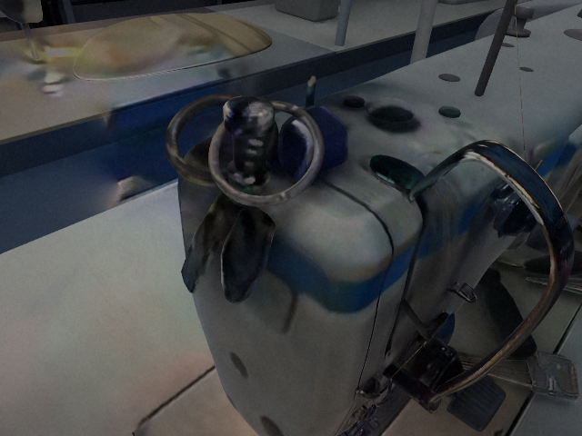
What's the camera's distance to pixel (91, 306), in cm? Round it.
It's about 34 centimeters away.
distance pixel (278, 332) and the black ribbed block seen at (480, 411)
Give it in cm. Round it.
~9 centimeters
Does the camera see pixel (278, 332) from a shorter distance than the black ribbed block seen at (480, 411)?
Yep
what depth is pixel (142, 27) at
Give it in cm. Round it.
Estimated at 84 centimeters.
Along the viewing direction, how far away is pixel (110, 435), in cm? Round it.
About 26 centimeters from the camera.
